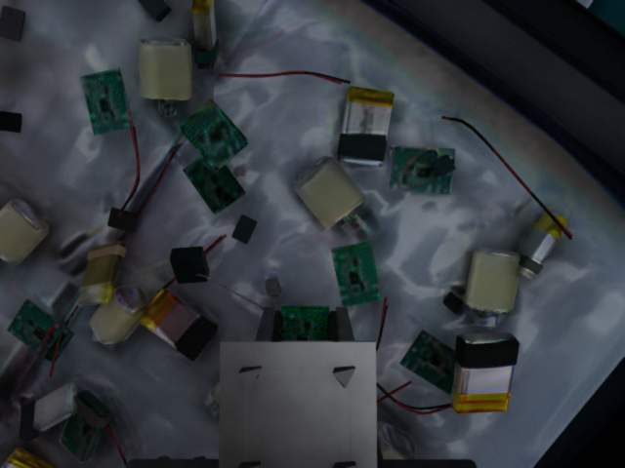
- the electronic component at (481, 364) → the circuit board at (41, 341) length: 19.3 cm
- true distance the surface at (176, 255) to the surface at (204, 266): 1.1 cm
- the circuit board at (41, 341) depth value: 27.1 cm
